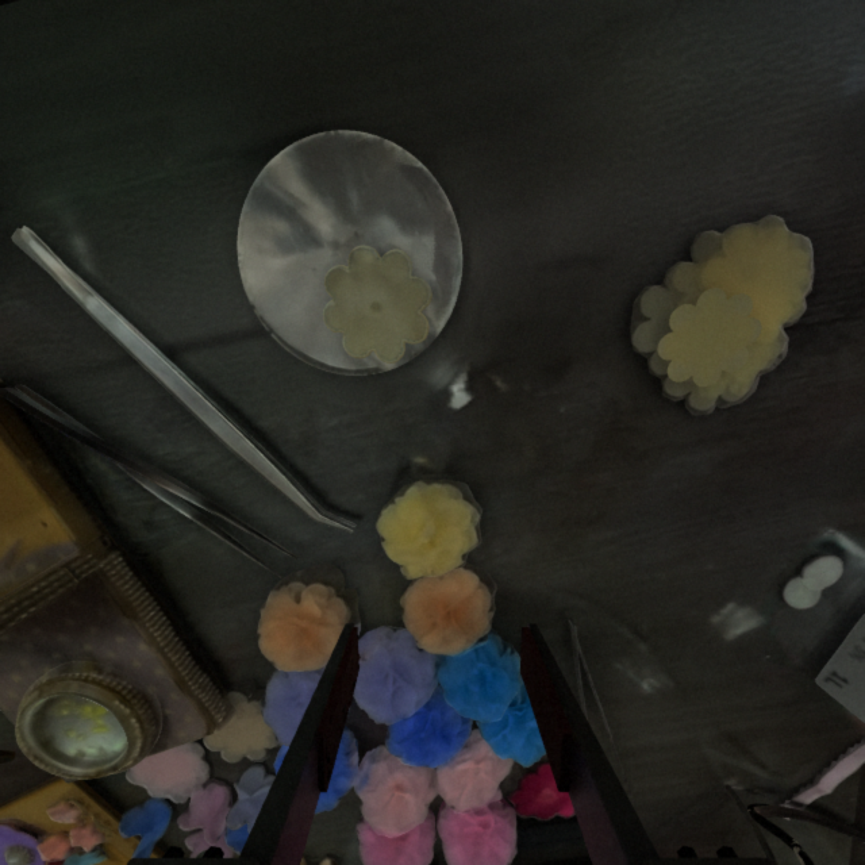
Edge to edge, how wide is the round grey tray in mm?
The round grey tray: about 96 millimeters.
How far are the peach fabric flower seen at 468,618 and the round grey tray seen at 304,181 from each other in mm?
Around 216 millimeters, point to point.
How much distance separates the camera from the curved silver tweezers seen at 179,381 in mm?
I'd say 144 millimeters.
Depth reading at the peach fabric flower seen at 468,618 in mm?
Approximately 166 millimeters.
